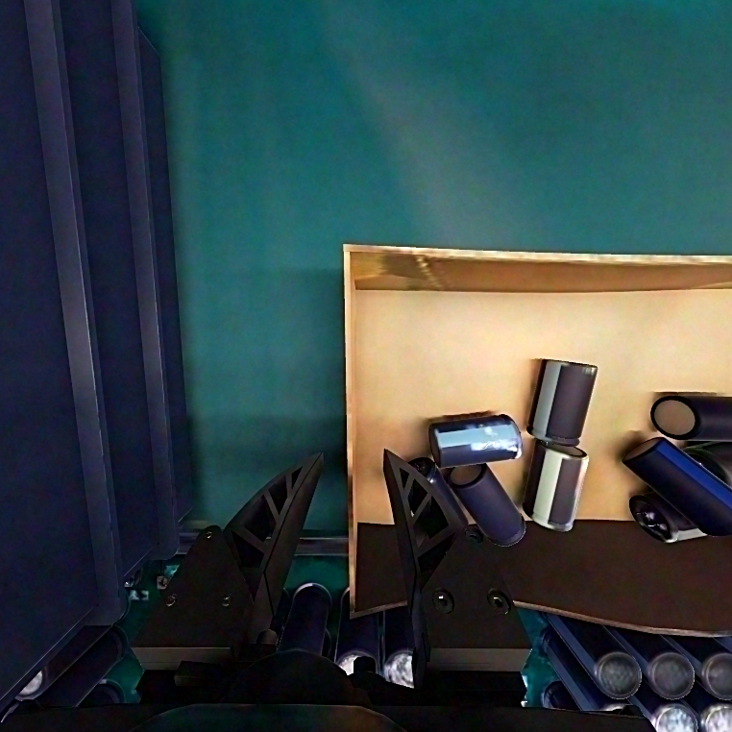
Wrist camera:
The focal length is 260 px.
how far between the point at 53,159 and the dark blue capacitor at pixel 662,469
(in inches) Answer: 16.5 inches
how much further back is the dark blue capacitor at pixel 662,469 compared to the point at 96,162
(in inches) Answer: 1.8 inches
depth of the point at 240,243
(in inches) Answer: 8.5 inches
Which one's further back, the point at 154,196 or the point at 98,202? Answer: the point at 154,196
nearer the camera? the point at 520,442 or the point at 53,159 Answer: the point at 53,159
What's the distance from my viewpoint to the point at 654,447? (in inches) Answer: 8.0 inches
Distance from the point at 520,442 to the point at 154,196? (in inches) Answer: 12.8 inches
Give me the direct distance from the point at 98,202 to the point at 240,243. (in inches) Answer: 3.2 inches
